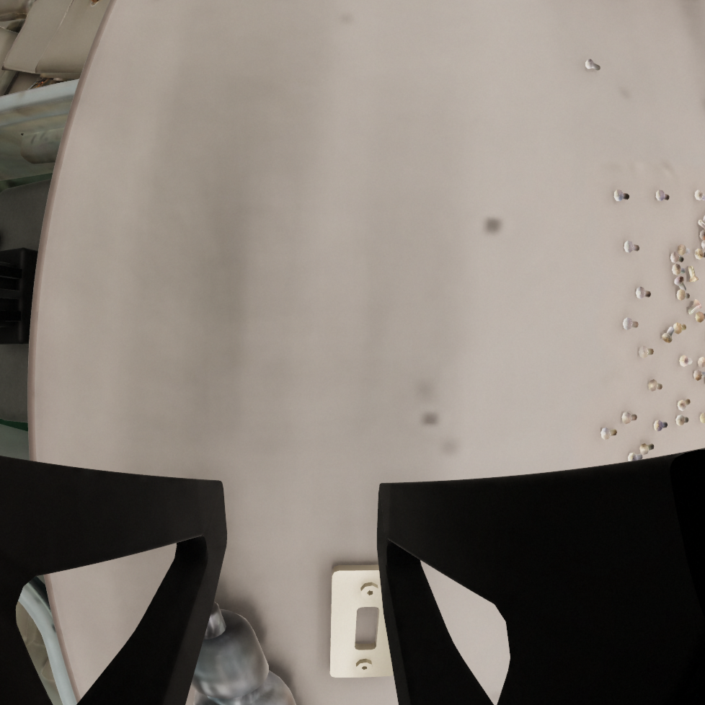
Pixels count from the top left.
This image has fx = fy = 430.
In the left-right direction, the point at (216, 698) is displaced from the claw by three centimetres to the left.
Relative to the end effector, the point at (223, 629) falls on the left.
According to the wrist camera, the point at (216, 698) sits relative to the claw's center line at seven centimetres down.
